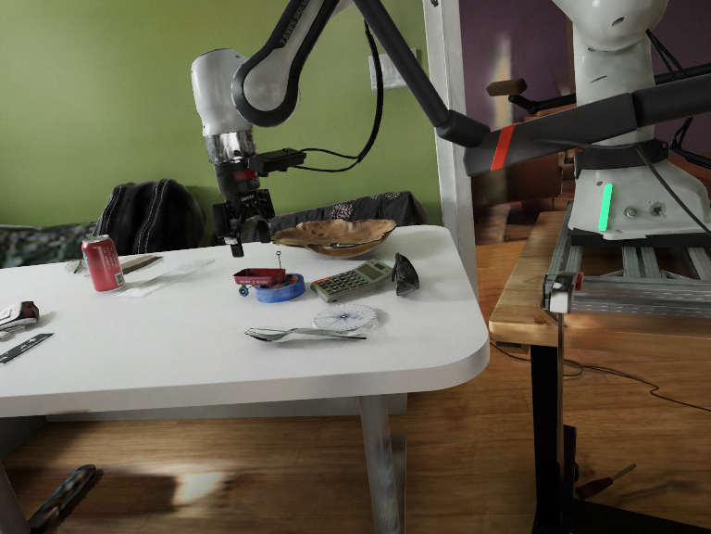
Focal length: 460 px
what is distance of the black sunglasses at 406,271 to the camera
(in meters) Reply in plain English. The camera's distance to the black sunglasses at 406,271 comes out to 0.869 meters.
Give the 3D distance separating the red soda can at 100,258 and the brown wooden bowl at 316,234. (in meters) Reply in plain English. The actual distance between the red soda can at 100,258 and the brown wooden bowl at 316,234 is close to 0.499 meters.
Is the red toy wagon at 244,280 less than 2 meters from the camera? yes
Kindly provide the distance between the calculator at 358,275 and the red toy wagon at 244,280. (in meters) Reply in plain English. The distance from the calculator at 358,275 to the red toy wagon at 244,280 is 0.218 meters.
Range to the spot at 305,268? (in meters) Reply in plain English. Along the camera's viewing axis, the spot at 305,268 is 1.032 meters out.
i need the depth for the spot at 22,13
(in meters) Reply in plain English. The spot at 22,13 appears at a camera distance of 1.789 meters.
